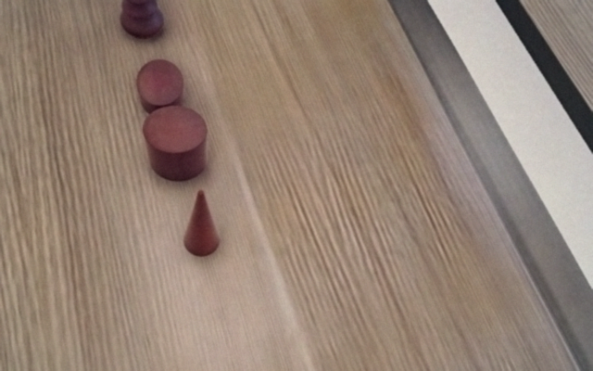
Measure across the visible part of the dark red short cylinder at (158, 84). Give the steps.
True size: about 3.4 cm
Edge pixels: (137, 90), (183, 79)
Apparent size = sqrt((183 - 137)^2 + (90 - 79)^2) = 47 px
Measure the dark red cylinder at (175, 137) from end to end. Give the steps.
True size: about 5.2 cm
Edge pixels: (175, 105), (175, 180)
Apparent size = 180 - 105 = 75 px
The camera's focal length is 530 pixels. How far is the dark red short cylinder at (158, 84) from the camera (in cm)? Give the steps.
Distance from the camera = focal length * true size / apparent size = 530 * 3.4 / 47 = 38.3 cm
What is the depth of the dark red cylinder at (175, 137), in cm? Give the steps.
Distance from the camera = focal length * true size / apparent size = 530 * 5.2 / 75 = 36.7 cm
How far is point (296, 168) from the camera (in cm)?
38.9
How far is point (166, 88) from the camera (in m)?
0.384
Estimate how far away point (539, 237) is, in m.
0.387
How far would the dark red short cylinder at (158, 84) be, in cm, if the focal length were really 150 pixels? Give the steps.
Distance from the camera = focal length * true size / apparent size = 150 * 3.4 / 47 = 10.9 cm
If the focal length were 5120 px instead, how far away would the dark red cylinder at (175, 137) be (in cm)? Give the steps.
Distance from the camera = focal length * true size / apparent size = 5120 * 5.2 / 75 = 355.0 cm
